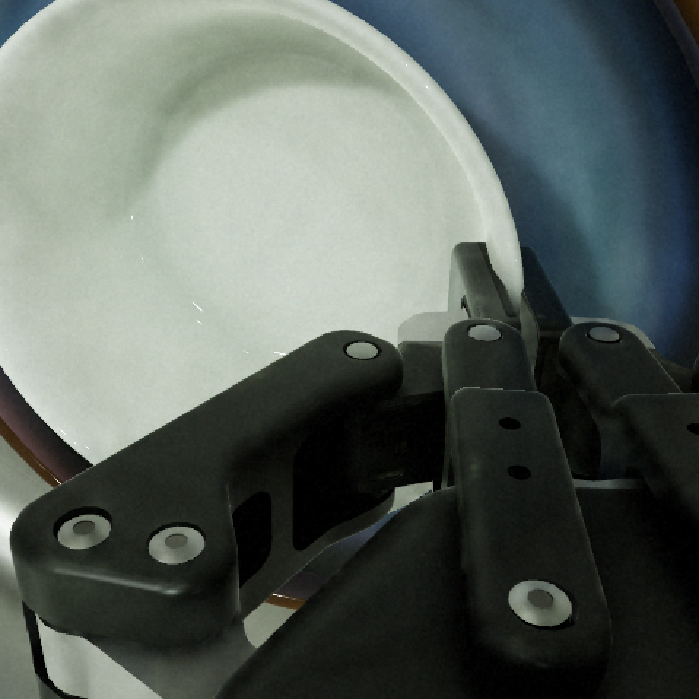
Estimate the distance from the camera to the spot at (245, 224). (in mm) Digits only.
204
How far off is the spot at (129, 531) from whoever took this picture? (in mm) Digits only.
87
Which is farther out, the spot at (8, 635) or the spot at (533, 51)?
spot at (8, 635)
